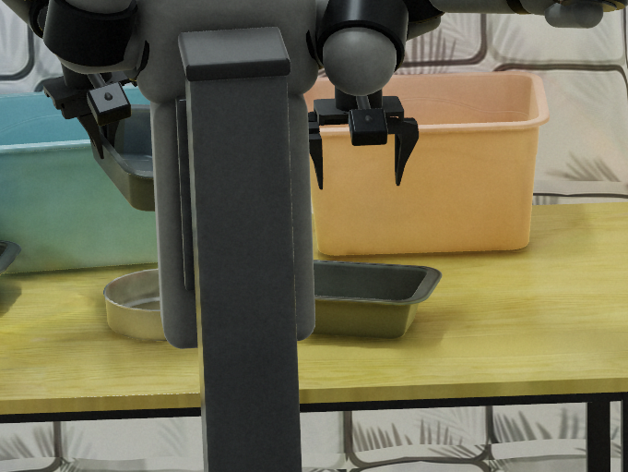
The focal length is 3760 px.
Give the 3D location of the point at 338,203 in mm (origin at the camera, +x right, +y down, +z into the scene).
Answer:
(31, -40, 4718)

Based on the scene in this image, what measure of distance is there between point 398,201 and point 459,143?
10.9cm

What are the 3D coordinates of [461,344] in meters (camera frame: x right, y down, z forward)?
(0.174, 0.127, 4.451)

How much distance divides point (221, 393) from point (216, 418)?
3.0 centimetres

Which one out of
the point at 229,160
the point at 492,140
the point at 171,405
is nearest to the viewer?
the point at 229,160

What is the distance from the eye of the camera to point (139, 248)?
4.733 meters

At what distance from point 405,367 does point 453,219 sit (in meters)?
0.389

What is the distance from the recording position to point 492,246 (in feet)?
15.563

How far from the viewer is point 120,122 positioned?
459.8cm

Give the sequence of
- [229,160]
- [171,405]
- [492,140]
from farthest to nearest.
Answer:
[492,140]
[171,405]
[229,160]

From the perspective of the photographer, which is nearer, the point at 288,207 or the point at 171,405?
the point at 288,207

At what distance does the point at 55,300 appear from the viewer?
4.635 m

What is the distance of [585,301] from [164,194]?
68.6 cm

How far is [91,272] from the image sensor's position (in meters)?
4.726

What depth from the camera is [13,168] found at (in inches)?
183.66

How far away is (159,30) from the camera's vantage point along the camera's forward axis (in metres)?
4.052

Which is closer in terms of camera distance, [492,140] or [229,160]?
[229,160]

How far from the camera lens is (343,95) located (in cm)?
445.3

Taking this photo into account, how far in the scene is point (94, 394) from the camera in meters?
4.334

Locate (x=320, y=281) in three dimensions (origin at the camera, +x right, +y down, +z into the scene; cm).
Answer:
(0.8, 5.5, 457.0)

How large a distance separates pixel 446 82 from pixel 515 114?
0.321ft

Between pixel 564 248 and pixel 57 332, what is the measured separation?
0.672 m
